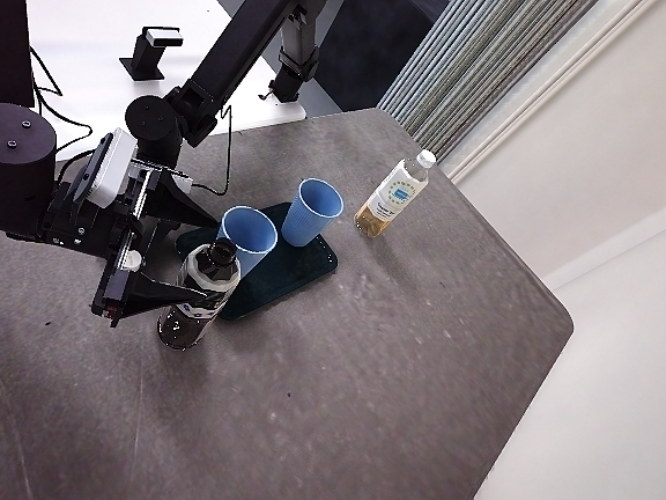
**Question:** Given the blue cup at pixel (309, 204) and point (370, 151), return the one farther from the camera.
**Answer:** point (370, 151)

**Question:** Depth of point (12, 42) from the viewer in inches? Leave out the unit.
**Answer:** 13.6

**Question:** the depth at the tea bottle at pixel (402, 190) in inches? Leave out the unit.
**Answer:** 31.0

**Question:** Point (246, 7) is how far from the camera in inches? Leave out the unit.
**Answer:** 23.3

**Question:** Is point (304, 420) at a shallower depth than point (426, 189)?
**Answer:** yep

